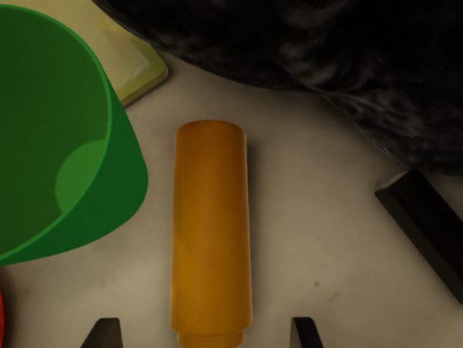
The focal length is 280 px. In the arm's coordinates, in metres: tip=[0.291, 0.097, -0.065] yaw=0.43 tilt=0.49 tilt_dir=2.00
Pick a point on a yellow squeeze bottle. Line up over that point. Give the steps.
Yellow squeeze bottle: pixel (223, 222)
Going straight down, the gripper lands at: (209, 324)
Gap right in the picture ≈ 0.005 m
Gap up in the picture ≈ 0.037 m
Picture right, in the arm's axes = (cos(yaw), sin(yaw)) = (cos(0.43), sin(0.43)) = (0.909, 0.417)
Picture up, in the arm's axes = (-sin(yaw), cos(yaw)) = (-0.417, 0.909)
Move = gap right · picture right + gap up · picture up = 0.005 · (0.909, 0.417) + 0.037 · (-0.417, 0.909) = (-0.011, 0.036) m
Target = tip + move = (0.291, 0.097) + (-0.011, 0.036) = (0.280, 0.133) m
Length of the move = √((-0.011)² + 0.036²) = 0.038 m
Lined up already (within 0.02 m)? 0.038 ≥ 0.02, so no
